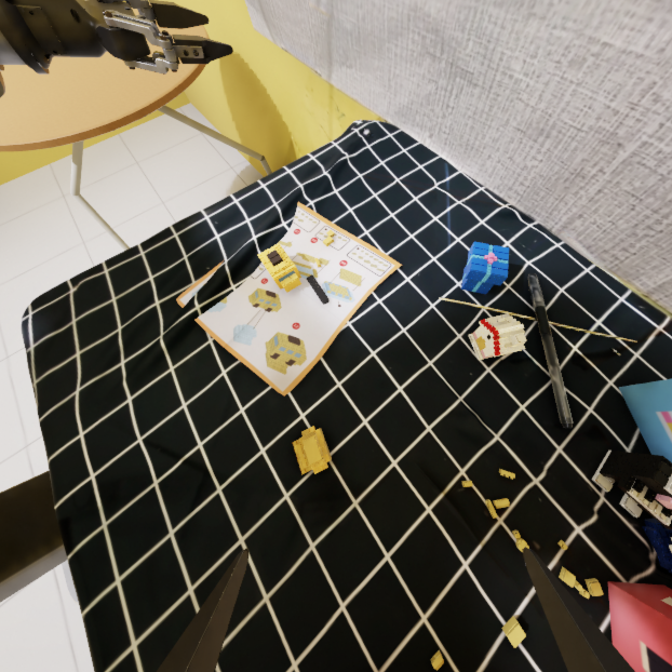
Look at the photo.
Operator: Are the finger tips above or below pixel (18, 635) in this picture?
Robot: above
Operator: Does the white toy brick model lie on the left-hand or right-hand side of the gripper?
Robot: right
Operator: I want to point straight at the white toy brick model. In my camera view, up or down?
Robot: up
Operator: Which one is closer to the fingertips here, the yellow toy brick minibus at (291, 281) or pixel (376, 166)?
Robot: yellow toy brick minibus
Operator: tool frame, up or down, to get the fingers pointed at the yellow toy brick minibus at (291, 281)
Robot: up
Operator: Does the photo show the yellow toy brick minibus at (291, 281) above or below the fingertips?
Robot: above
